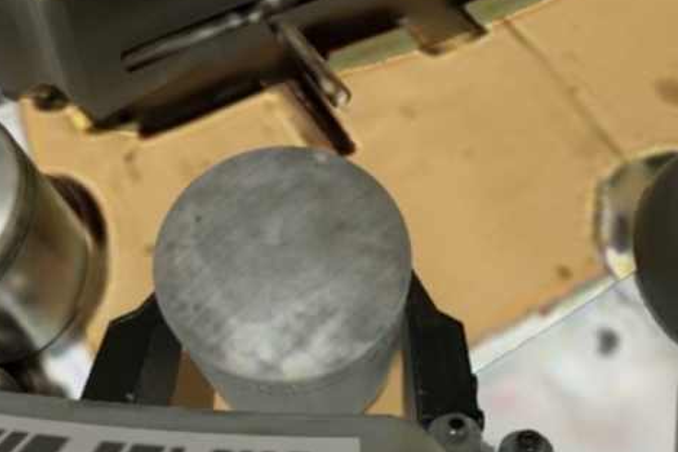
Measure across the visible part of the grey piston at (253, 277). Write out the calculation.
Actual size ≈ 5.2 cm
Edge pixels: (152, 276), (409, 281)
Size in pixels = √((409 - 152)² + (281 - 276)²) = 257 px
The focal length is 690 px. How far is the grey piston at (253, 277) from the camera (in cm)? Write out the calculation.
Depth = focal length × actual size / size in pixels = 690 × 5.2 / 257 = 14.0 cm
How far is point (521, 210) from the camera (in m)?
0.22
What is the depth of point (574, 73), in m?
0.25
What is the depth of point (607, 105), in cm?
24.3
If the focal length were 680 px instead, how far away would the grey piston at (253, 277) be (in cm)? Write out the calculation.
Depth = focal length × actual size / size in pixels = 680 × 5.2 / 257 = 13.8 cm
